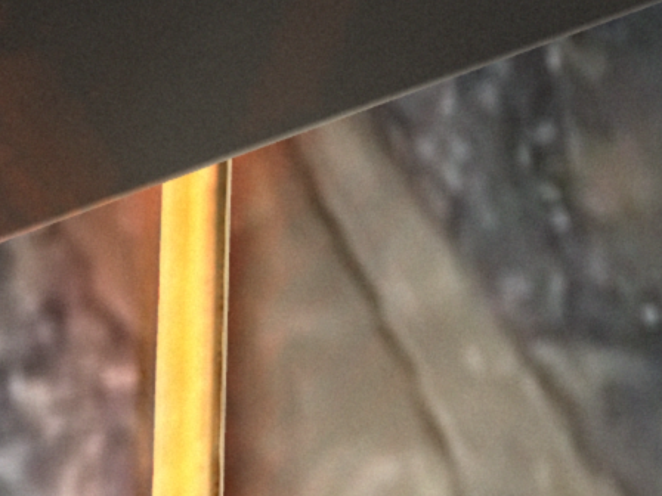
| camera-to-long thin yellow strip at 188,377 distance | 96.0 cm |
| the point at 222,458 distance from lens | 96.1 cm |
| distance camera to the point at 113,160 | 86.1 cm |
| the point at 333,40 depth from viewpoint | 85.7 cm |
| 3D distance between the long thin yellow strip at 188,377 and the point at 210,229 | 3.1 cm |
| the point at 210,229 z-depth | 97.4 cm |
